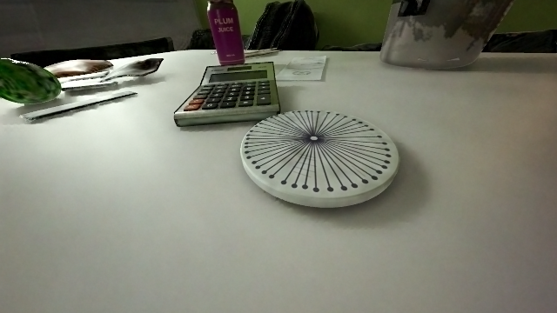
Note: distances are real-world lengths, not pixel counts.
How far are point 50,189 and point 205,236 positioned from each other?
11.4cm

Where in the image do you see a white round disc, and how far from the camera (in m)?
(349, 148), 0.103 m

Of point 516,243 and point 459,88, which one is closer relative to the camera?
point 516,243

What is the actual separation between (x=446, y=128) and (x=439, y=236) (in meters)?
0.110

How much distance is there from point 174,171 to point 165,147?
0.123ft

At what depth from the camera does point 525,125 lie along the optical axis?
129 mm

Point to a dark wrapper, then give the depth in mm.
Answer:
[141,65], 352 mm

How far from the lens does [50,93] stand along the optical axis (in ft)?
0.821

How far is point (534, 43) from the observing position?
0.522 metres

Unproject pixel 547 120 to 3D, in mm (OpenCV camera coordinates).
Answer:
(219, -29, 133)

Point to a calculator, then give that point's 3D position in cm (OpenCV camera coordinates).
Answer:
(213, 101), at (-6.7, -5.7, 17.0)

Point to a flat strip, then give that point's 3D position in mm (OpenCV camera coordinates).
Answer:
(34, 117), at (-286, -45, 192)

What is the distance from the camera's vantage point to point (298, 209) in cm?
8.1

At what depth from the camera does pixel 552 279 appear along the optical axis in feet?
0.180

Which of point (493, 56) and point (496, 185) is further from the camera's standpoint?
point (493, 56)

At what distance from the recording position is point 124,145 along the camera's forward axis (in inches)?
5.46

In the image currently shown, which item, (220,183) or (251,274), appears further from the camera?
(220,183)

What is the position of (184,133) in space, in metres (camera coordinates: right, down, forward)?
(-0.087, -0.021, 0.150)

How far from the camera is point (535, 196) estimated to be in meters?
0.080

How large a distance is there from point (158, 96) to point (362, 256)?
306 millimetres

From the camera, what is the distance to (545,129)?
0.124 m
